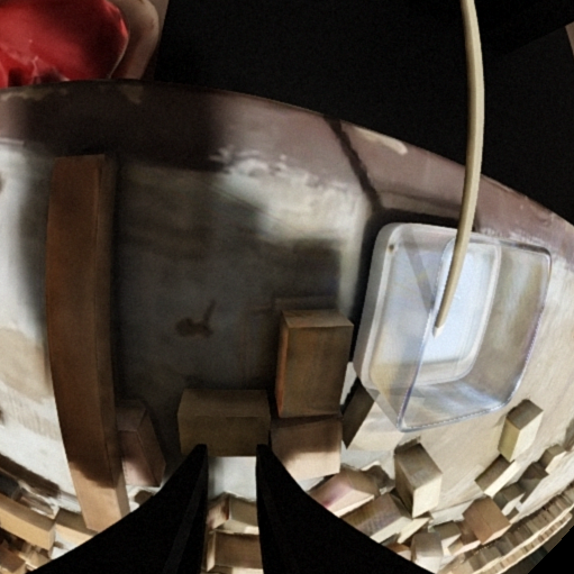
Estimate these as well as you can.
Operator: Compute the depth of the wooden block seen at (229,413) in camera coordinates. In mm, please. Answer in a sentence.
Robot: Relative to the camera, the wooden block seen at (229,413) sits at a depth of 92 mm.
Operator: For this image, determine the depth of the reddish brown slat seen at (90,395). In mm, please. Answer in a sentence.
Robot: The camera is separated from the reddish brown slat seen at (90,395) by 75 mm.
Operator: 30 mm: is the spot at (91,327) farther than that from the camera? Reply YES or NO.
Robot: YES.
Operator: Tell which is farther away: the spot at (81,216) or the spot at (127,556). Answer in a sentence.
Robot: Comparing the spot at (127,556) and the spot at (81,216), the more distant object is the spot at (81,216).
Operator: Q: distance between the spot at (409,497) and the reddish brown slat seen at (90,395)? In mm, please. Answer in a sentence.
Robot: A straight line from the spot at (409,497) to the reddish brown slat seen at (90,395) would be 144 mm long.
